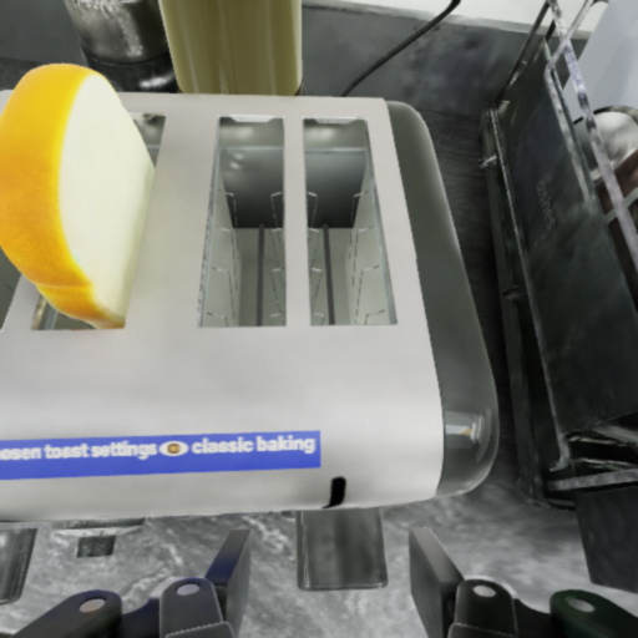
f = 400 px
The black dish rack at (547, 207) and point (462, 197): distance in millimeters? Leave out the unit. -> 163
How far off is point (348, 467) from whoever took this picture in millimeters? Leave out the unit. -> 152
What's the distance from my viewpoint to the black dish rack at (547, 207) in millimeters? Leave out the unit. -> 308
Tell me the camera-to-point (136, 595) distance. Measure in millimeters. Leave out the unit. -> 275
